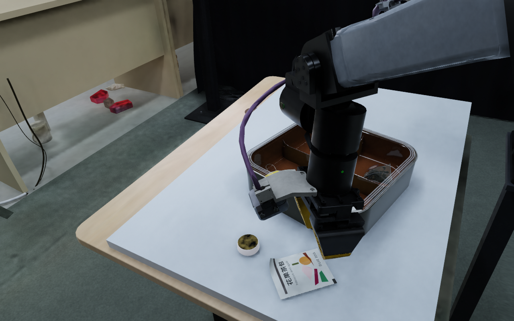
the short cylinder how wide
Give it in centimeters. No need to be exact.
4
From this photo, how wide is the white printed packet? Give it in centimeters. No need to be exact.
9
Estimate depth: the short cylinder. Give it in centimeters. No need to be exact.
58
